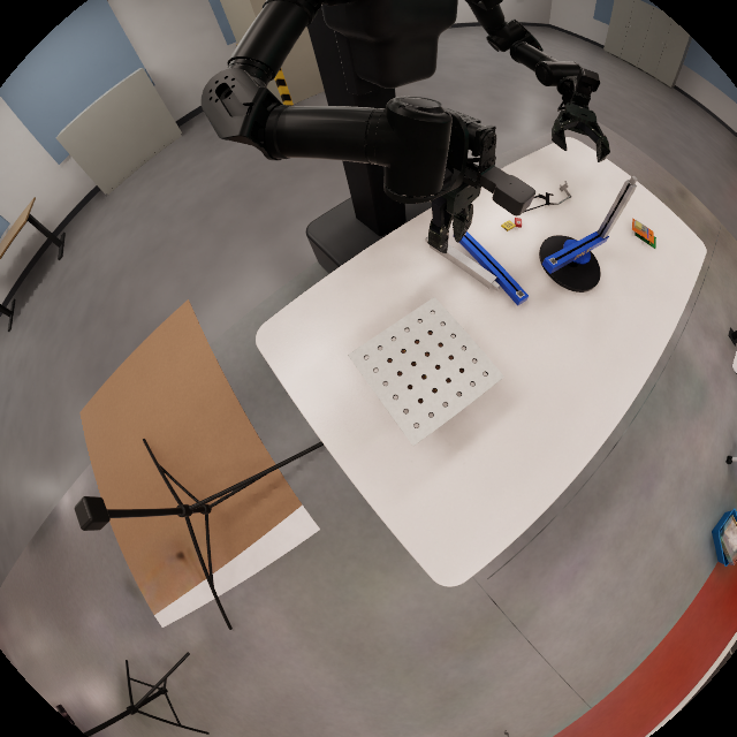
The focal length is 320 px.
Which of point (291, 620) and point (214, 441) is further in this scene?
point (214, 441)

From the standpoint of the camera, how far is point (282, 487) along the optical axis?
1269 millimetres

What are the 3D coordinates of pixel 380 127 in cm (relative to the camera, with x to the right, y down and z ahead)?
(1.3, -26.7, 28.3)

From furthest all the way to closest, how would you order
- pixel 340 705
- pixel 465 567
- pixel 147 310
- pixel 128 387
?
pixel 147 310
pixel 128 387
pixel 340 705
pixel 465 567

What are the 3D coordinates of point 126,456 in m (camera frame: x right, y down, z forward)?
(-1.389, 0.505, 1.413)

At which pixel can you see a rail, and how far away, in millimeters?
[515, 290], 547 millimeters

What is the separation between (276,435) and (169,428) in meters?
0.640

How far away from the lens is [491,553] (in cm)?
42.1

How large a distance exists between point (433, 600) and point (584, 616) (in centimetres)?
73.8

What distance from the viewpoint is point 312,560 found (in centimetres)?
115.5

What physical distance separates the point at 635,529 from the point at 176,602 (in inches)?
89.16

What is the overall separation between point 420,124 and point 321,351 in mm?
409

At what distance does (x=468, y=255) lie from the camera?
0.606 metres

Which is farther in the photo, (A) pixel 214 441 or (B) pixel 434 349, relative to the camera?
(A) pixel 214 441

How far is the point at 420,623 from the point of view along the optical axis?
1.007 metres

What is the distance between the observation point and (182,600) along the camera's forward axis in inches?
44.09

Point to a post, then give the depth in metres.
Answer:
(470, 264), 0.574 metres

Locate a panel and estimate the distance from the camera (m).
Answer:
(457,382), 0.441 m

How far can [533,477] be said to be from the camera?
0.451 meters

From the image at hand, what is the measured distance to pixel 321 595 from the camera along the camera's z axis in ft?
3.597
